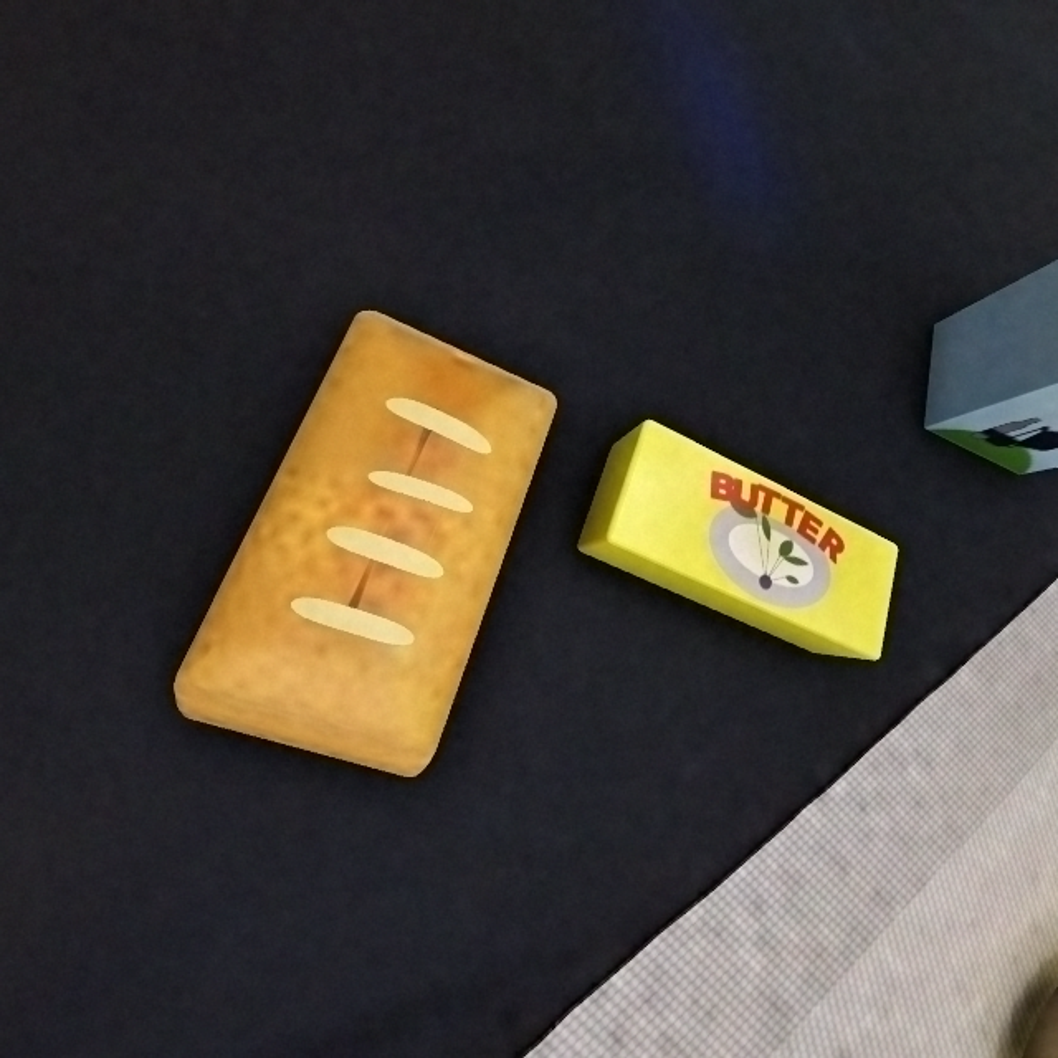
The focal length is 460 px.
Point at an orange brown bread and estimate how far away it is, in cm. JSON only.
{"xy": [422, 480], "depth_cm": 8.7}
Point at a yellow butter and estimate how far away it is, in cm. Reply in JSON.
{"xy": [650, 490], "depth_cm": 11.2}
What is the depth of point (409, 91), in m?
0.136
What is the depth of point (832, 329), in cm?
16.6
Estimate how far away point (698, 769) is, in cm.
12.7
